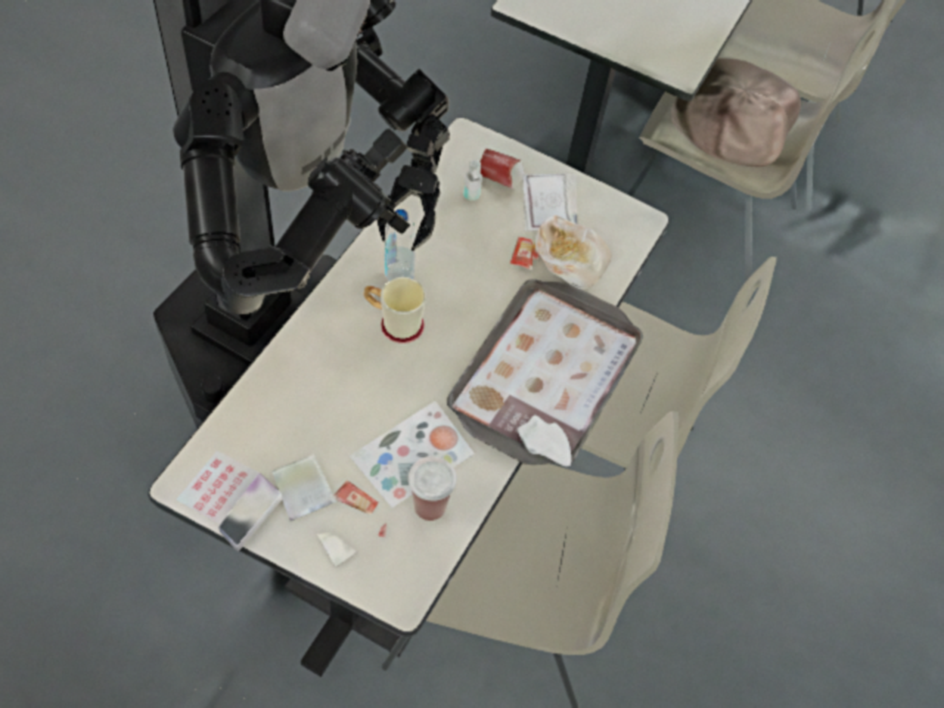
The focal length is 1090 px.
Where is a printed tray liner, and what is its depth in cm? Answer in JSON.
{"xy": [556, 368], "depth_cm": 232.8}
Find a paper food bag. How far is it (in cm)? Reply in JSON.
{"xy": [587, 266], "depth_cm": 245.7}
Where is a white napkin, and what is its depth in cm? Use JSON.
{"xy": [553, 437], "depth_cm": 219.4}
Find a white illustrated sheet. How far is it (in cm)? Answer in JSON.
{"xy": [419, 440], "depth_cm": 221.2}
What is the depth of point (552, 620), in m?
2.365
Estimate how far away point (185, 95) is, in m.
2.156
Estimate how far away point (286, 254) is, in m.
1.809
